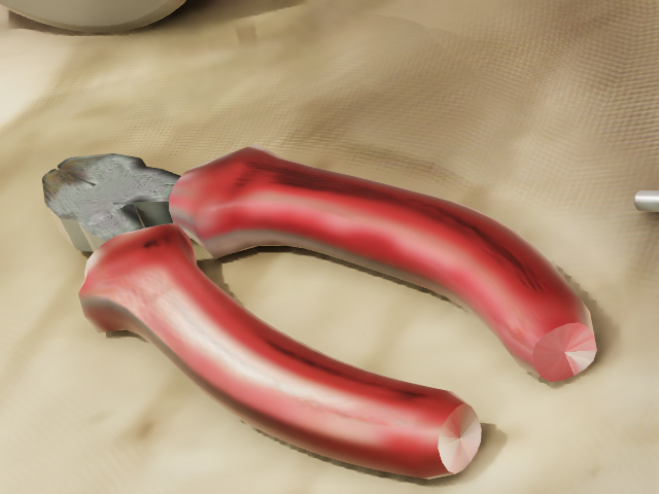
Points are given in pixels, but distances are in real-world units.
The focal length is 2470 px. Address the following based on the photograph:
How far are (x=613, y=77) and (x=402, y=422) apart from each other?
0.465ft

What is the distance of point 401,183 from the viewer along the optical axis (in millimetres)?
607

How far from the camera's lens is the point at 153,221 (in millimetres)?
622

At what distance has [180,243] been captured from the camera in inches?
23.47

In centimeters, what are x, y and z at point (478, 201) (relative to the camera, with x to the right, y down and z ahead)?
(3.5, -1.1, 58.7)

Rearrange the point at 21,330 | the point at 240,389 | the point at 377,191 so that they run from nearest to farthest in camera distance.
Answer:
the point at 240,389
the point at 377,191
the point at 21,330

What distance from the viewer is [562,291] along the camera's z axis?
0.520 m

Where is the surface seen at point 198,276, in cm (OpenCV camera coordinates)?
(-3.1, 0.7, 57.9)

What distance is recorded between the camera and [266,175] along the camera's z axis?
602 millimetres

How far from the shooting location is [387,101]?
0.642 metres

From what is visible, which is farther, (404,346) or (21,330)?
(21,330)

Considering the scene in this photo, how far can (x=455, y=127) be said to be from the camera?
0.618 m

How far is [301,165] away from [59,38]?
0.169 metres

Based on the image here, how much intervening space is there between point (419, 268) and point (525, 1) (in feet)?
0.418

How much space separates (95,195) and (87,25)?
0.389ft

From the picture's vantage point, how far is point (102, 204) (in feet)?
2.054

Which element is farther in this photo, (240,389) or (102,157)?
(102,157)
